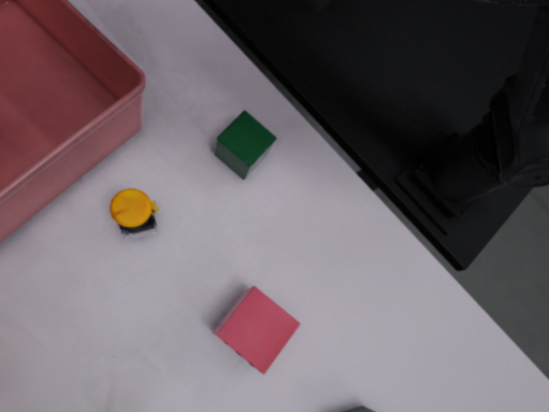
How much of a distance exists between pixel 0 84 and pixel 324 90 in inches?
15.12

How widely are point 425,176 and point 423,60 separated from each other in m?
0.197

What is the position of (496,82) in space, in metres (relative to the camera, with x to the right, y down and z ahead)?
(0.336, -0.186, 0.622)

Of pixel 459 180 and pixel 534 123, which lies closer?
pixel 534 123

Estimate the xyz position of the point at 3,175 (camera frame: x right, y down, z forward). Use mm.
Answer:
(-284, -31, 426)

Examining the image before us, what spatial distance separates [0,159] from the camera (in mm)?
430

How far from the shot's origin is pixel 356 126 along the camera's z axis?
549mm

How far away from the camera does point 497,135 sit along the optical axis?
0.419 m

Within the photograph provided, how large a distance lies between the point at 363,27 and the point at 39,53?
0.424 m

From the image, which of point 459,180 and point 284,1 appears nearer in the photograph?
point 459,180

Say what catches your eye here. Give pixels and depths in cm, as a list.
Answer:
- pink cube [257,332]: 39.0 cm
- green cube [239,142]: 44.8 cm

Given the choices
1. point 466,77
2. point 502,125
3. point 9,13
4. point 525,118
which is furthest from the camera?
point 466,77

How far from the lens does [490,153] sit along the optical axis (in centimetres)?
42.9

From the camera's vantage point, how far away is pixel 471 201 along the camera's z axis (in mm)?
519

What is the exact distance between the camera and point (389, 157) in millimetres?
547

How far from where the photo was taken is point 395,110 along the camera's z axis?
0.569 meters

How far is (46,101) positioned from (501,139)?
0.487 metres

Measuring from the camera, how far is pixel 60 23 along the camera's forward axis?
0.430m
